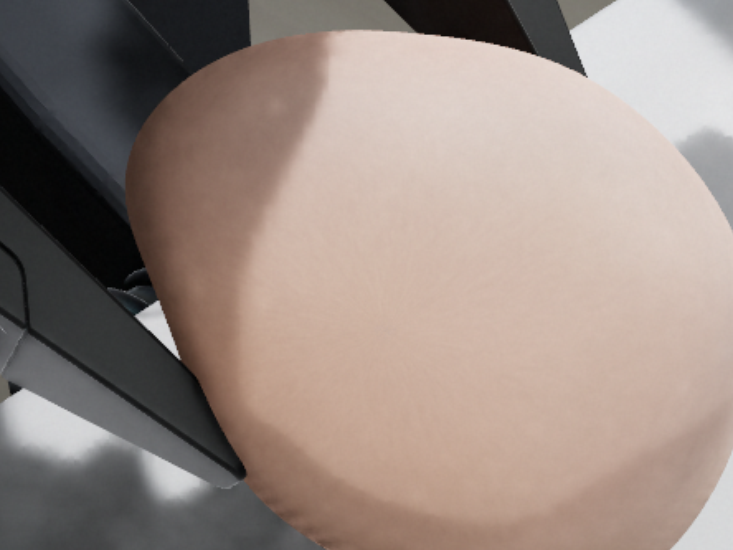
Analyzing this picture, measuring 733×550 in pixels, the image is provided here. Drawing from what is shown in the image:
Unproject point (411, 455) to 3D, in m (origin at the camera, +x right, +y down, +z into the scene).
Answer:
(0.006, 0.023, 0.192)

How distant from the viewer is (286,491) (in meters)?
0.201

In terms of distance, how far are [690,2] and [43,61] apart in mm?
371

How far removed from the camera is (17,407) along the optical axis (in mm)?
317

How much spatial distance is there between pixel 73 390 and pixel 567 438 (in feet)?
0.217

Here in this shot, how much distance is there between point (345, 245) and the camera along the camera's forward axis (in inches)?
7.40

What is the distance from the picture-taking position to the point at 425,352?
0.188 meters

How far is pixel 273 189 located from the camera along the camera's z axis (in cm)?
19.1

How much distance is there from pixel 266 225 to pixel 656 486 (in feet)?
0.205

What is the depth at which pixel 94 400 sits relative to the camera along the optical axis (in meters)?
0.206

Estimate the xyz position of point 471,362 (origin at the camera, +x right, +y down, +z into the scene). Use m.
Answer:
(0.013, 0.011, 0.188)

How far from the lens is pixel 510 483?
0.631 feet

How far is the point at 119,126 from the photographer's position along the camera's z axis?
68.1 cm
